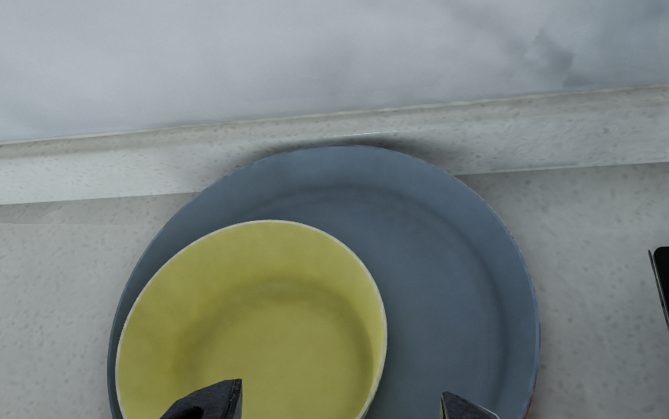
Tell me the distance from the camera to the spot at <296, 63>. Measure in meters.
Somewhere near 0.321 meters.
Looking at this photo, what's the depth of the spot at <647, 190>, in meters?
About 0.340 meters from the camera.
Determine whether the spot at <540, 157> is positioned farther from the camera than the spot at <97, 207>. Yes or no?
No
Judge whether the spot at <325, 75> lies more than 0.5 meters away from the camera. Yes or no?
No
